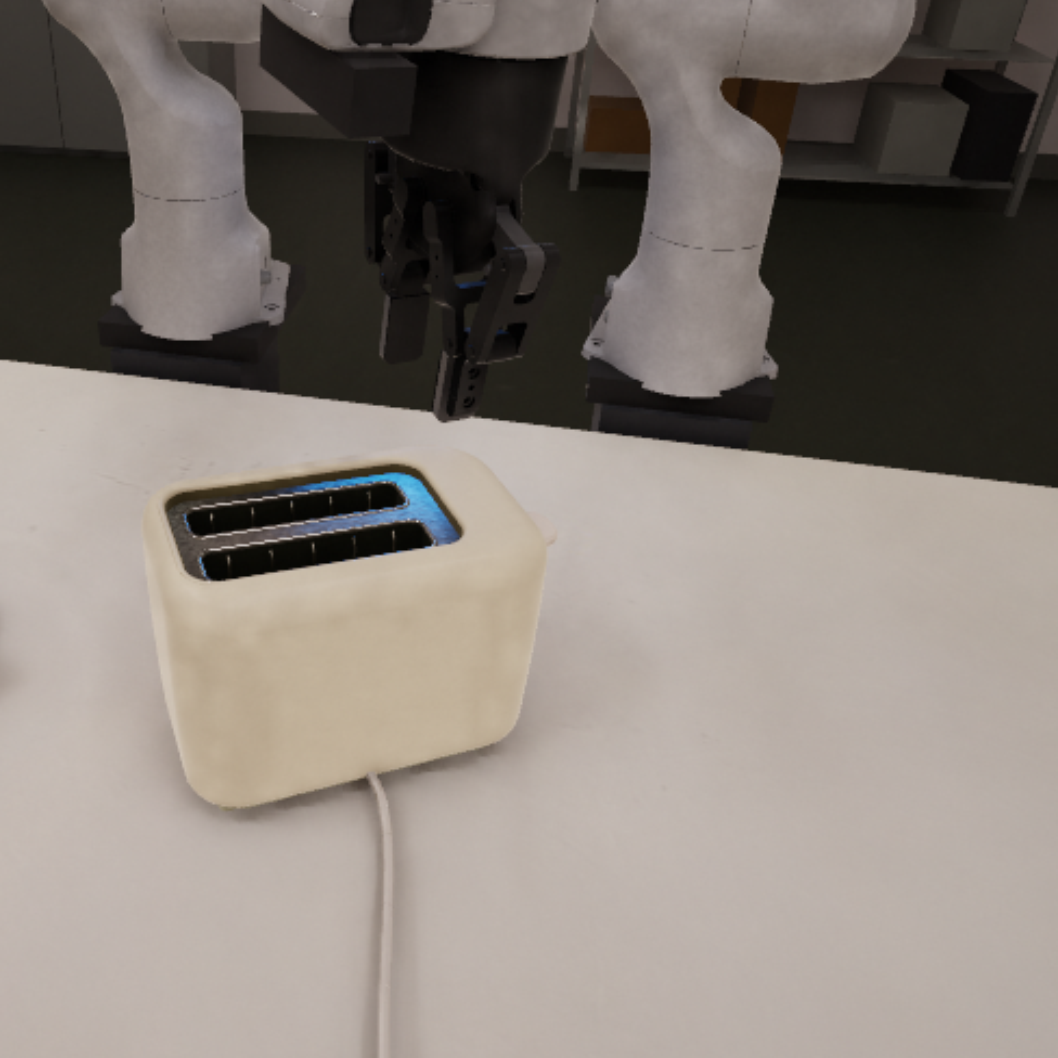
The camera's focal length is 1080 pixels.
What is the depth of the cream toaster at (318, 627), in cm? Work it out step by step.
Actual size ≈ 21.5 cm
Edge pixels: (156, 652), (541, 595)
Size in pixels = √((541 - 156)² + (652 - 595)²) = 389 px
Depth = focal length · actual size / size in pixels = 1080 · 21.5 / 389 = 59.7 cm
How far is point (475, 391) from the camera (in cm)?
50.1
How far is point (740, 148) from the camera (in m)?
0.916
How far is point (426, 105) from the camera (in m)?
0.428
